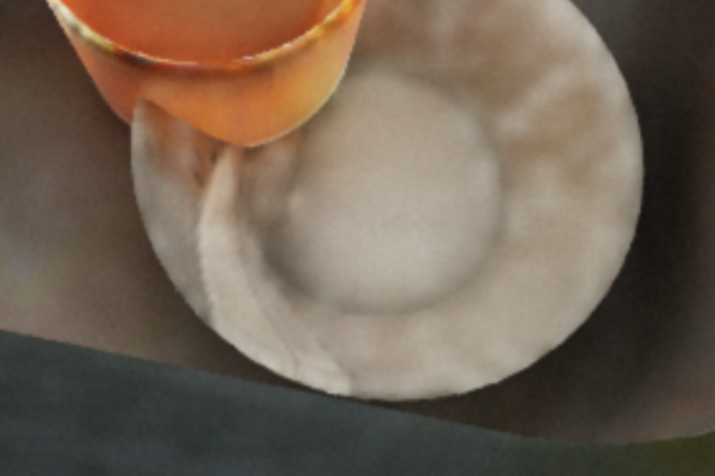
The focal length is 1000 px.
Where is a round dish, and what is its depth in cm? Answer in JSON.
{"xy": [495, 129], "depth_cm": 29.8}
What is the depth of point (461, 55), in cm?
29.9
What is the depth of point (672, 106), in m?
0.274
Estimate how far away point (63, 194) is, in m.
0.297
